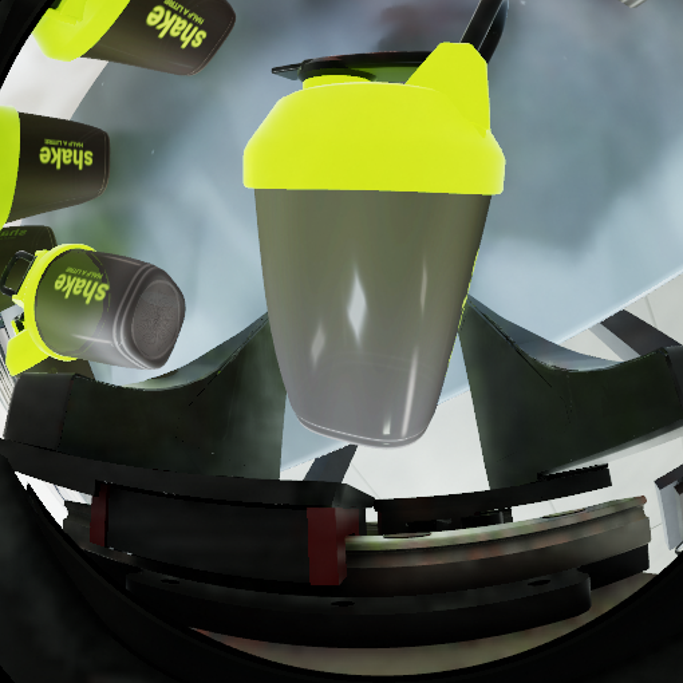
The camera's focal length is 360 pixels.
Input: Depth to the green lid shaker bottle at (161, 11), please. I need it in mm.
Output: 114 mm or so.
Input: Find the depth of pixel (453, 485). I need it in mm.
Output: Pixel (453, 485) sits about 1238 mm away.
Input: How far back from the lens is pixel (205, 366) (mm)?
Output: 91 mm or so.
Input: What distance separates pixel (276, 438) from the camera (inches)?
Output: Approximately 5.1 in.
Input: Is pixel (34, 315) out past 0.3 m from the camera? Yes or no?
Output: no
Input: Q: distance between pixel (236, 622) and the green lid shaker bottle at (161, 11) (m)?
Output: That's roughly 0.228 m.
